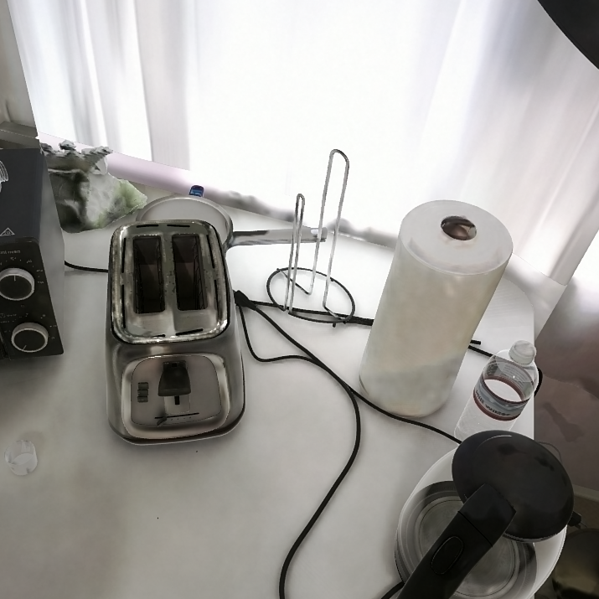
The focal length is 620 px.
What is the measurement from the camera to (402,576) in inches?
26.85

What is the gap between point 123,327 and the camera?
2.245 feet

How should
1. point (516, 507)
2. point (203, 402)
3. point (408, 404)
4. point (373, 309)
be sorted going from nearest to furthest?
1. point (516, 507)
2. point (203, 402)
3. point (408, 404)
4. point (373, 309)

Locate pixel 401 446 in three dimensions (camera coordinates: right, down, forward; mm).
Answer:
(137, 198, 827)

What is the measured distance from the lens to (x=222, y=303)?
2.377 feet

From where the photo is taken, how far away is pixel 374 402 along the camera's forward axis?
0.860m

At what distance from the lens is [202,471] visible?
2.541 ft

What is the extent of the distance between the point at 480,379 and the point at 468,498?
21.5cm

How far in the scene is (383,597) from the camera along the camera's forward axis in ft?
2.218

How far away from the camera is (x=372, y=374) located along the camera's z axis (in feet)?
2.733

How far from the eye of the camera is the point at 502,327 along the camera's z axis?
3.281 ft

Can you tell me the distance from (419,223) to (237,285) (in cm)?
38.7

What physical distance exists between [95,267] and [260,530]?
20.12 inches

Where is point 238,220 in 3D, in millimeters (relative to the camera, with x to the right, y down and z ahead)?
(-111, -143, 1119)

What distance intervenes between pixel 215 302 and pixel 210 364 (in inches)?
2.94

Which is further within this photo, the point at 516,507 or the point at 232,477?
the point at 232,477

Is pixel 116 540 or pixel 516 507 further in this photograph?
pixel 116 540
